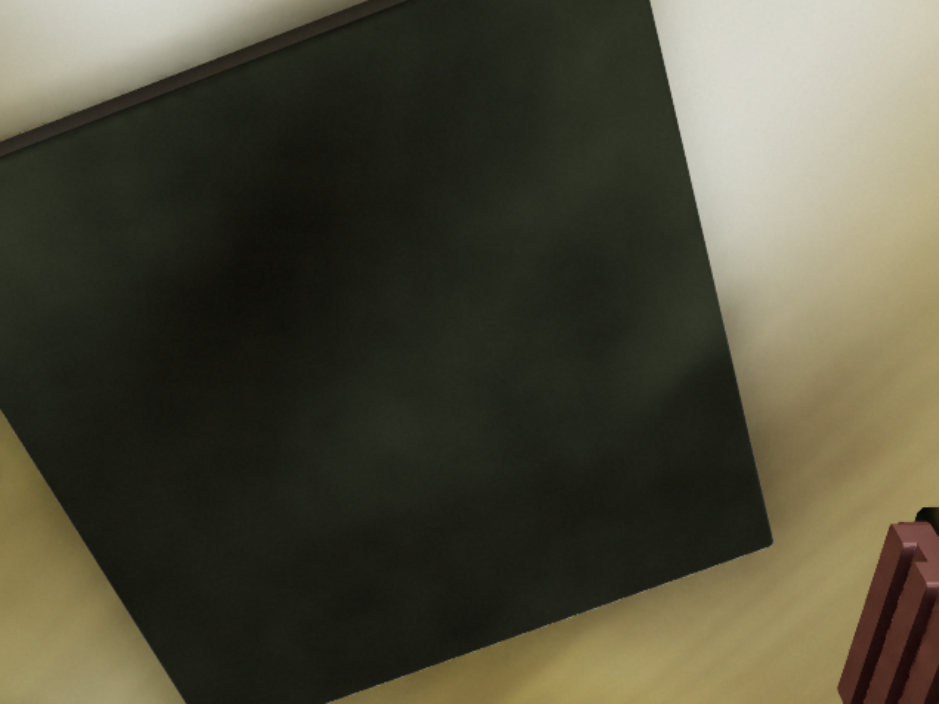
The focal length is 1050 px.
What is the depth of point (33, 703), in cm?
14.1
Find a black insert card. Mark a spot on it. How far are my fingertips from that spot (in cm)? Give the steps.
Where the fingertips would meet: at (387, 500), depth: about 9.8 cm
Black insert card: at (419, 317), depth: about 11.2 cm
Ahead = object depth - fingertip depth = 11.2 - 9.8 = 1.4 cm
Right of the fingertips: about 0.3 cm
Down from the fingertips: about -1.7 cm
Straight-line distance = sqrt(ahead^2 + right^2 + down^2) = sqrt(1.4^2 + 0.3^2 + (-1.7)^2) = 2.2 cm
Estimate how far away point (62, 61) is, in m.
0.10
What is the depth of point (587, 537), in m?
0.13
